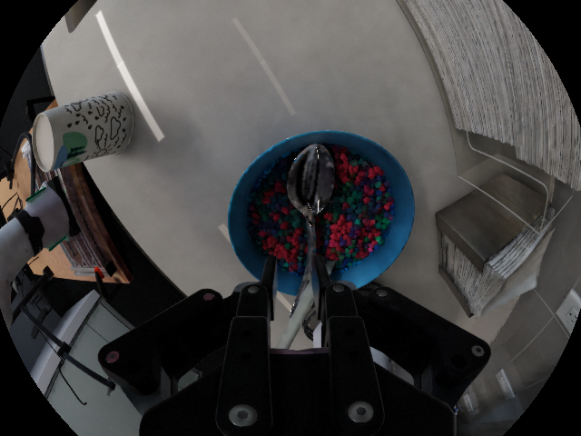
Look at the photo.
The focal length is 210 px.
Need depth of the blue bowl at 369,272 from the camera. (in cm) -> Looks like 21.8 centimeters.
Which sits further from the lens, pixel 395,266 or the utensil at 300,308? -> Pixel 395,266 is deeper.
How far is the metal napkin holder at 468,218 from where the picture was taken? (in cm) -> Roughly 20.3 centimeters.
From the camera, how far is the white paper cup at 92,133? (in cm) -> The depth is 13.0 centimeters.
